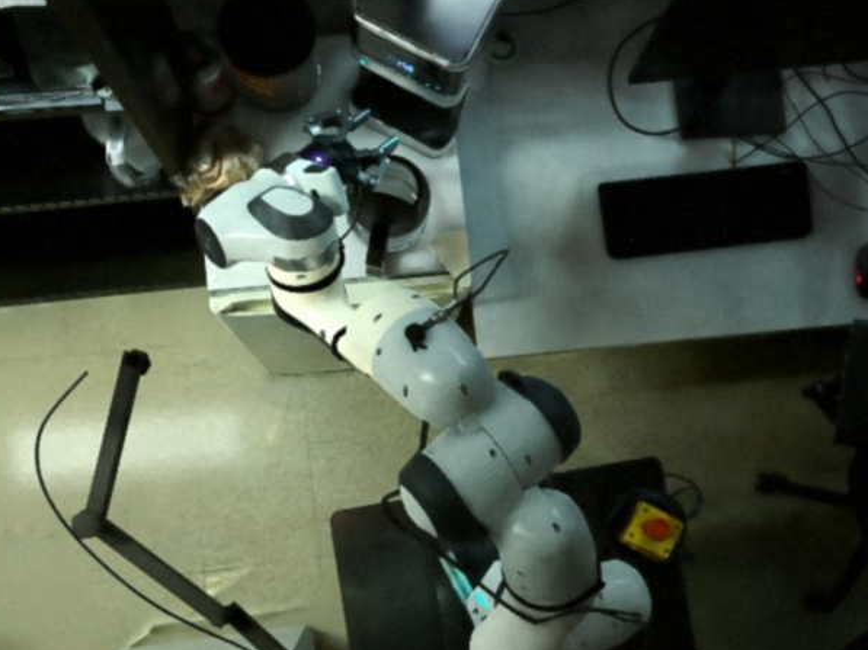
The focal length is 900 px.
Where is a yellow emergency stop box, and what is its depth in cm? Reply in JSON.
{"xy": [641, 522], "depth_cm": 154.7}
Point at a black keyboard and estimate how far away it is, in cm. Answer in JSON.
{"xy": [784, 204], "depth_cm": 187.1}
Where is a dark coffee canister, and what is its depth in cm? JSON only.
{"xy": [288, 101], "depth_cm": 161.9}
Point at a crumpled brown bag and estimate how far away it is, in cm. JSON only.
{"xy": [237, 151], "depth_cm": 159.2}
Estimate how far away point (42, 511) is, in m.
2.340
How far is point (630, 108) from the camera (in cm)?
188.7
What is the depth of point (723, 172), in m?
1.859
